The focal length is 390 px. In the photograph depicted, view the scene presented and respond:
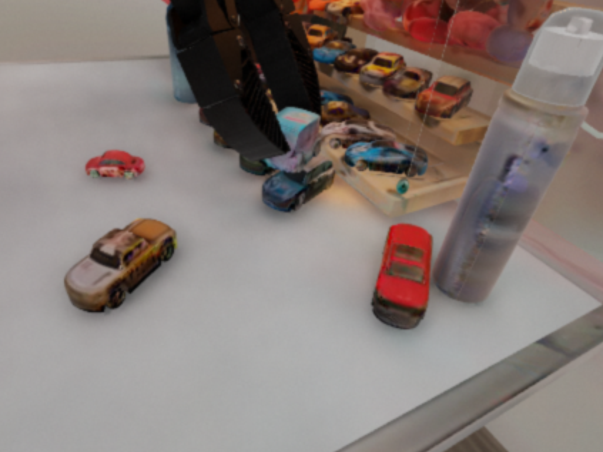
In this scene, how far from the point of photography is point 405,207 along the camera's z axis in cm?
28.6

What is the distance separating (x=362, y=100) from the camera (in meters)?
0.443

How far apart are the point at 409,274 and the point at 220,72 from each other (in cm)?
14.3

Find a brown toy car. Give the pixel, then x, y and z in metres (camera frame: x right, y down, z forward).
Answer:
[148,244], at (-0.084, 0.010, 0.214)

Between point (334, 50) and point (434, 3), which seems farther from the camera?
point (334, 50)

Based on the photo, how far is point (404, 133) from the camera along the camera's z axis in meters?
0.376

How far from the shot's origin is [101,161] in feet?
0.949

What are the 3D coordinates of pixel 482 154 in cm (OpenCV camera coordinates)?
(8.5, -3.4, 18.4)

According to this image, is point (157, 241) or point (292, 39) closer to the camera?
point (157, 241)

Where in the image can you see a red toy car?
(397, 275)

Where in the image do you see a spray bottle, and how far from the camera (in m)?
(505, 197), 0.180 m

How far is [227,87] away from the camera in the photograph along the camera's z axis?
19.2 centimetres

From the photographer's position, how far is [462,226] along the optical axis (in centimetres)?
20.2

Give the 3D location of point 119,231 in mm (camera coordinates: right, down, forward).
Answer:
(-99, 3, 209)

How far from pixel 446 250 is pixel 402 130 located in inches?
7.77

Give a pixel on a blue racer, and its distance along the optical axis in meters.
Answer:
[374, 153], 0.301 meters

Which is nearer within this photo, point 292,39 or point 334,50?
point 292,39

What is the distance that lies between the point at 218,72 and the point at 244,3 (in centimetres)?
7.7

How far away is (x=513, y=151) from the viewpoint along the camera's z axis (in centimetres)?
16.9

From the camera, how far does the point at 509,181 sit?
17.6 centimetres
